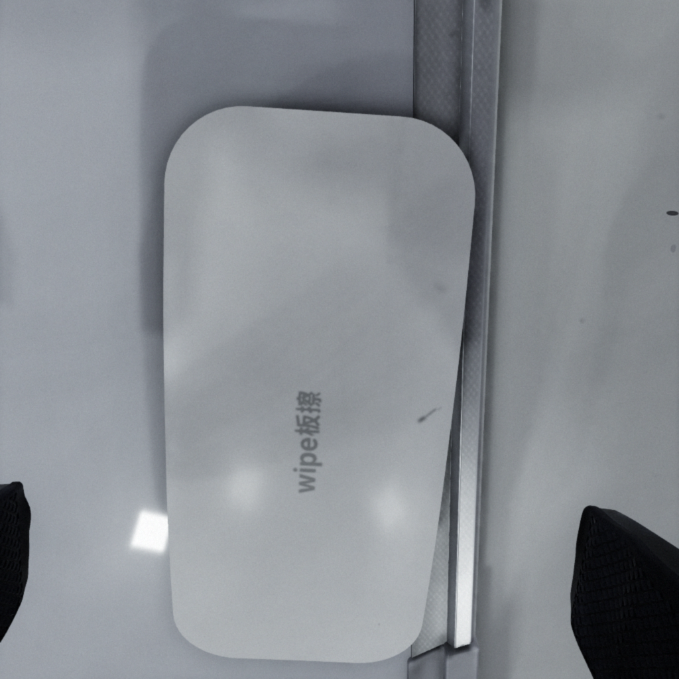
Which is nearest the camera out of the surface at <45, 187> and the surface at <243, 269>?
surface at <243, 269>
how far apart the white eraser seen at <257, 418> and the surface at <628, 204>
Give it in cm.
10.9
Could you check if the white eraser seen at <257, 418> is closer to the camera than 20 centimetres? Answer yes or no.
Yes.
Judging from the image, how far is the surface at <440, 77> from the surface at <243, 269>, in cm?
6.2
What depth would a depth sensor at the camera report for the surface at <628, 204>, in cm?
16.0
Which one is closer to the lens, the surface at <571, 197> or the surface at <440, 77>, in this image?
surface at <440, 77>
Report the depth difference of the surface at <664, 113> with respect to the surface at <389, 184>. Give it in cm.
3.4
